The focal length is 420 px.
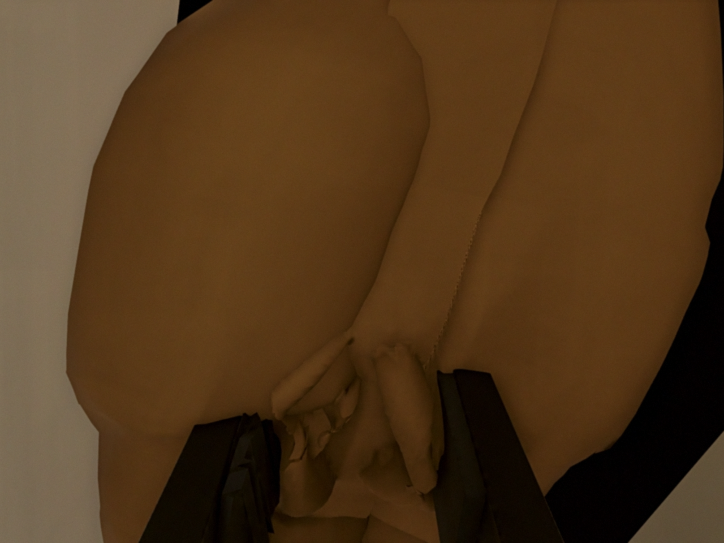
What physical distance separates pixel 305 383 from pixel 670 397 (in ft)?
0.246

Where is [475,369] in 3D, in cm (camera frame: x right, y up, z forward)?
(2.2, -1.9, 8.1)

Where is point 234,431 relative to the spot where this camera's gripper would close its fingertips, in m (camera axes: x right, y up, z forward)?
(-0.020, -0.004, -0.038)

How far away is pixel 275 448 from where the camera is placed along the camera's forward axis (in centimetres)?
8.5

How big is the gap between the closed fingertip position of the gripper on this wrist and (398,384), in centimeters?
3.7

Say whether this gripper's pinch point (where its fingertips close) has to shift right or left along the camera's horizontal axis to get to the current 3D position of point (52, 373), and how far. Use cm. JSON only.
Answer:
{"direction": "left", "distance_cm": 5.3}

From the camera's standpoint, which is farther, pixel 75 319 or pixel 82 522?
pixel 82 522

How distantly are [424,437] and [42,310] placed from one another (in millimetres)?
65

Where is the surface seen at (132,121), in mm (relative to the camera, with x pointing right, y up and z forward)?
(-35, 23, 63)

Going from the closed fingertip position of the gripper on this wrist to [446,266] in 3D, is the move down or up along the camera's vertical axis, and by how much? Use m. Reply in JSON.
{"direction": "up", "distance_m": 0.023}

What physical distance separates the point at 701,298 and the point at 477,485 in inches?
2.70

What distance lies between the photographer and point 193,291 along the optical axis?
62mm

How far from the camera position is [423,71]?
6.6 centimetres

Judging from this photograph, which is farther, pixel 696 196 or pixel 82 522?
pixel 82 522

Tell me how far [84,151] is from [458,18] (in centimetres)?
6.1

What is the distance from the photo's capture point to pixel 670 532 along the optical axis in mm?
68

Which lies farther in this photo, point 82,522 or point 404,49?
point 82,522

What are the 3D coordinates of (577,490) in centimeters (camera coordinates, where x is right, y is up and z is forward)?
(5.5, -5.6, 10.7)

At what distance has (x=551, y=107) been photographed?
72 millimetres

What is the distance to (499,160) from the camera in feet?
0.242

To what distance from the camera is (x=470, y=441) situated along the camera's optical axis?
0.068 m

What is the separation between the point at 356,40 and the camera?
60 millimetres

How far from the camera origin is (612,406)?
0.270ft

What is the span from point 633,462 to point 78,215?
0.116 m
